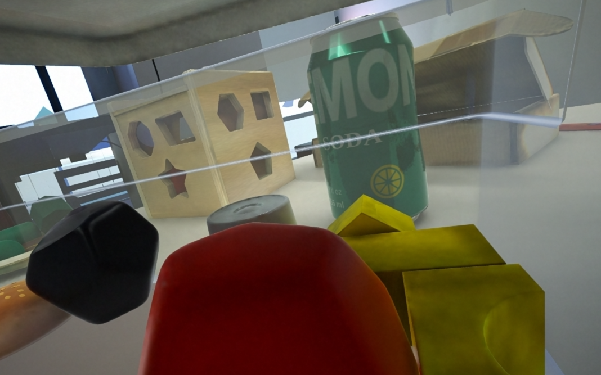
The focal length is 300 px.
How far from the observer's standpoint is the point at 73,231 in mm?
133

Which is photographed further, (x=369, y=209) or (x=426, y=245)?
(x=369, y=209)

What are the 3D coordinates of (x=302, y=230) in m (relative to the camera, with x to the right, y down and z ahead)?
(0.000, 0.009, 0.066)

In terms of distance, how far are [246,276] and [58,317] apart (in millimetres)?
164

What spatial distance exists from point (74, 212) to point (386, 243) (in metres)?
0.16

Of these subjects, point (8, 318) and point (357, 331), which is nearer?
point (357, 331)

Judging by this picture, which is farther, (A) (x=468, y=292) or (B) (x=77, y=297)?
(B) (x=77, y=297)

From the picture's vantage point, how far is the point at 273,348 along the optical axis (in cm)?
4.3

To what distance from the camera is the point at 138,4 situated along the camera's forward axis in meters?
0.11

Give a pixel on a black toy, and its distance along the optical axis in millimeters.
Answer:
(80, 270), 130 millimeters

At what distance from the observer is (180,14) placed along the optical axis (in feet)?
0.46

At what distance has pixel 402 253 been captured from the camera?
0.10m

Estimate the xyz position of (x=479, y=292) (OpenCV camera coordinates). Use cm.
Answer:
(4.2, 2.5, 7.2)

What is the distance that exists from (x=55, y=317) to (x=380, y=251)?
167mm

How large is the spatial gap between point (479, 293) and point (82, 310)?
158 mm

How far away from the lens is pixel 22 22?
0.367 ft

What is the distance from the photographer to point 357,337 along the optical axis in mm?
46

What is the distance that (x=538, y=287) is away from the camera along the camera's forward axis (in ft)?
0.23
